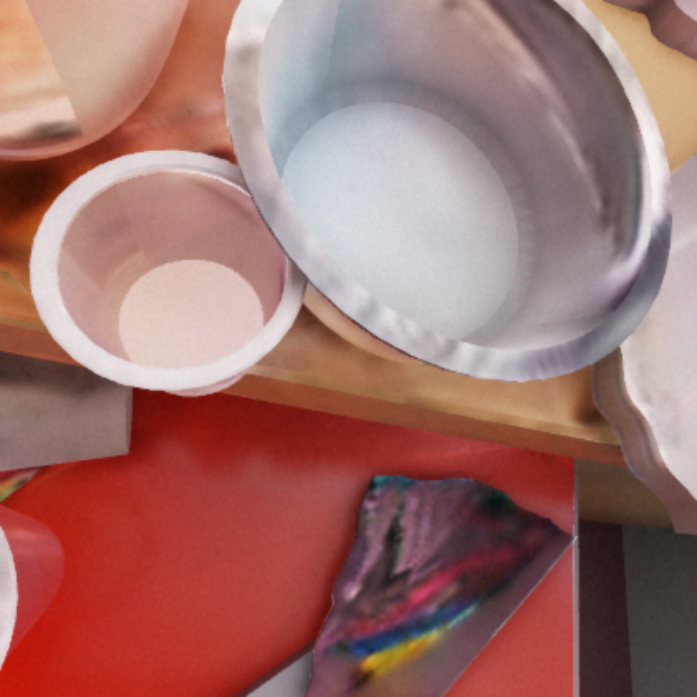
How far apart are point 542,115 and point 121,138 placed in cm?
14.1

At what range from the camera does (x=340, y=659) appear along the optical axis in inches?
9.20

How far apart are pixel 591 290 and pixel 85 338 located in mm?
138

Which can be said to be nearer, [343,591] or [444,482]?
[343,591]

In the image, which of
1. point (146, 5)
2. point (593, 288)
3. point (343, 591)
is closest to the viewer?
point (146, 5)

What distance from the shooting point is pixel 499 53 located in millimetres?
165

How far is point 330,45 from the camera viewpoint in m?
0.153

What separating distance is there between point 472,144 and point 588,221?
2.18 inches

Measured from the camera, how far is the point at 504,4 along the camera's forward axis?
15.3cm

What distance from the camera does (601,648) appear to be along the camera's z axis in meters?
1.019

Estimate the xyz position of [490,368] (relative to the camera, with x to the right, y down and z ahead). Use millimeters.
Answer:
(34, 5, 111)

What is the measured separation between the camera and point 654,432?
0.521ft

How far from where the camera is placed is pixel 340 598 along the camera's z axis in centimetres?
24.5

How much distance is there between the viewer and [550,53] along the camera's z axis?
0.158 meters

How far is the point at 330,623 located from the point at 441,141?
23.0 cm

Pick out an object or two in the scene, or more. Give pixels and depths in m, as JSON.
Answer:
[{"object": "silver-grey bowl", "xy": [477, 232], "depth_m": 0.181}, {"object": "coloured packet", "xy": [472, 575], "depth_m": 0.269}, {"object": "small translucent container", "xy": [161, 273], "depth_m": 0.151}]

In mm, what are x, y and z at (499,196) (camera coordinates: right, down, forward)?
(60, -58, 187)
